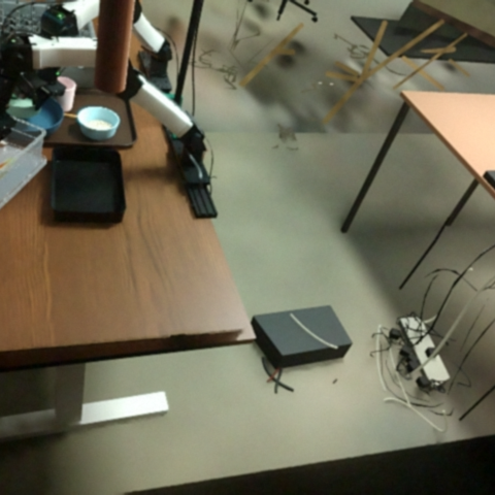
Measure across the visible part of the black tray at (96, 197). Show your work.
True size ≈ 18.7 cm
Edges: (50, 184), (123, 185)
Size in the image = sqrt((123 - 50)^2 + (185 - 184)^2) = 73 px
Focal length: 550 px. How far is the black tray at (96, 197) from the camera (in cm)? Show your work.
Depth = focal length * true size / size in the image = 550 * 18.7 / 73 = 140.9 cm
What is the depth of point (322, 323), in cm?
220.0
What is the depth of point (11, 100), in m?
1.60
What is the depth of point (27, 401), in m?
1.82
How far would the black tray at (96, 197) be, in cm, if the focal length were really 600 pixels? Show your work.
Depth = focal length * true size / size in the image = 600 * 18.7 / 73 = 153.7 cm
